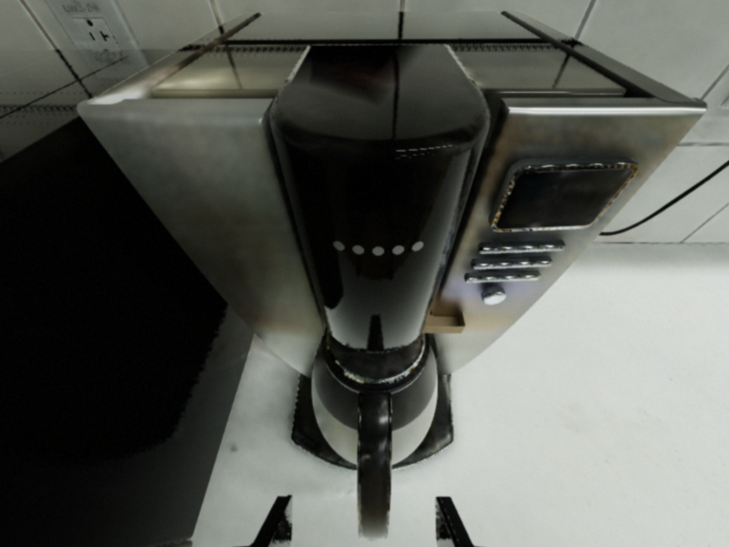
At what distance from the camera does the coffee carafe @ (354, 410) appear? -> ~20.6 centimetres
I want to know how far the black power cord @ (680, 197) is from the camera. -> ~37.8 centimetres
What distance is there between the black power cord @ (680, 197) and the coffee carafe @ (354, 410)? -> ~53.4 centimetres
